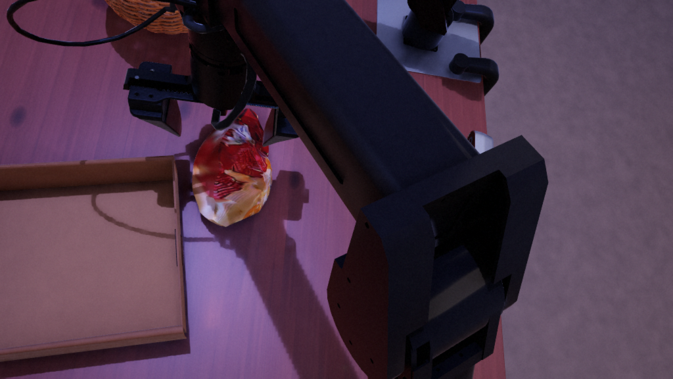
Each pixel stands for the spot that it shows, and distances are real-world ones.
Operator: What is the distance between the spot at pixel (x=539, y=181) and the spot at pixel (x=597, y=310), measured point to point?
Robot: Roughly 1501 millimeters
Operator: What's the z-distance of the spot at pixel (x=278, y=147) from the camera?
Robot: Roughly 652 millimeters
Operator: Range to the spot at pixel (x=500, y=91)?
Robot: Roughly 1731 millimeters
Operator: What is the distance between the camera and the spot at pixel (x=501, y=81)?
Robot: Roughly 1749 millimeters
